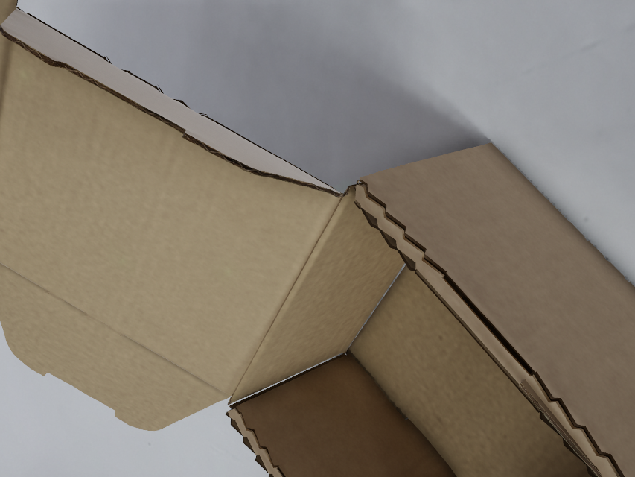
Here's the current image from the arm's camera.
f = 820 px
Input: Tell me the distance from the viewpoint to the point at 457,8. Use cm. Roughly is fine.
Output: Around 25 centimeters
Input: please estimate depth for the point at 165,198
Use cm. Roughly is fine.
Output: Around 24 centimeters
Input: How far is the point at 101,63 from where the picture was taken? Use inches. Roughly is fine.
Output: Around 8 inches
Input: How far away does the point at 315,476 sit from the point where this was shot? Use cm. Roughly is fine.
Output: Around 27 centimeters
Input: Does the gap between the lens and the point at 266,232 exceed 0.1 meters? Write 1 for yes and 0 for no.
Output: 1
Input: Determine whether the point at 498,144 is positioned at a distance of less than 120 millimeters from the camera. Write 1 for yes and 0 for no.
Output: 0
